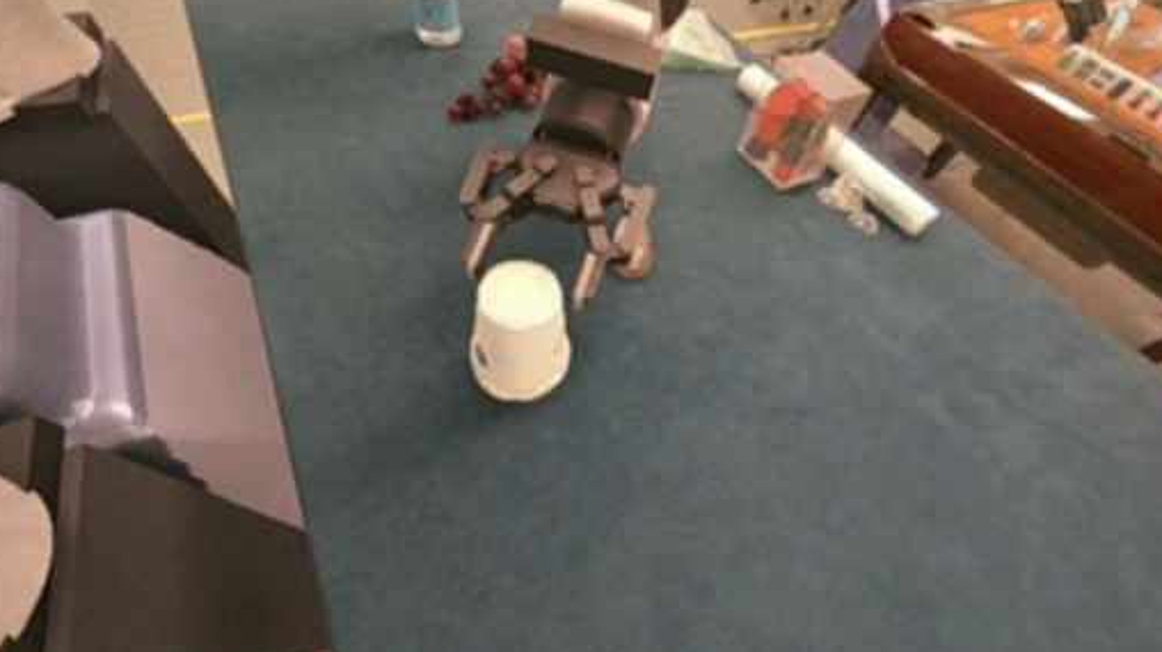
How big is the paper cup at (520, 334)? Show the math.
Real size: about 10.1 cm
Endpoints: (520, 260), (520, 395)
Size in pixels = 395 - 260 = 135 px
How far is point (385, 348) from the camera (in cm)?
36.2
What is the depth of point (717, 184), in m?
0.538
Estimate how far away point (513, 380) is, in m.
0.332
